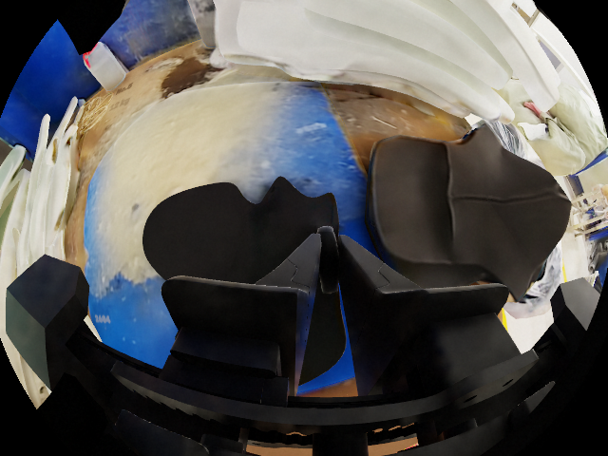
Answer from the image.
Q: Estimate the distance from the camera to the spot at pixel <152, 311>. Answer in inches.
A: approximately 5.8in
Q: If I drew a straight line from the glue bottle at pixel <107, 75> to the spot at pixel <553, 222>, how long would it be in inches?
A: approximately 23.0in
Q: What's the range from the camera to the glue bottle at pixel <107, 75> in inches?
A: approximately 7.6in
